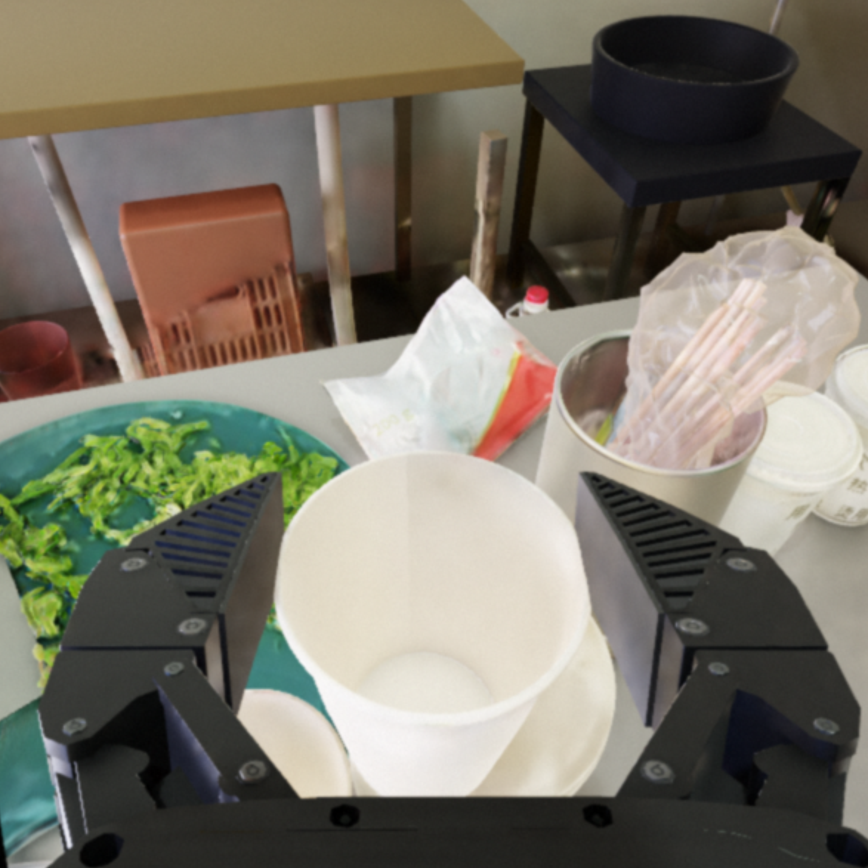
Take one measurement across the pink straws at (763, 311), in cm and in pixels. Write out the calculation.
Actual span ≈ 12.0 cm
Edges: (625, 410), (839, 257)
Span in pixels = √((839 - 625)² + (410 - 257)²) = 263 px
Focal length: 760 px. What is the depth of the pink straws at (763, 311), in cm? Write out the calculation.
Distance = focal length × actual span / span in pixels = 760 × 12.0 / 263 = 34.7 cm
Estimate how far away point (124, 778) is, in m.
0.101
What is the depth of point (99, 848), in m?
0.071
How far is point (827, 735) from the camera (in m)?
0.104
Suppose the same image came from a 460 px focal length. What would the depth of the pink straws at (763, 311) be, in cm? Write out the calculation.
Distance = focal length × actual span / span in pixels = 460 × 12.0 / 263 = 21.0 cm
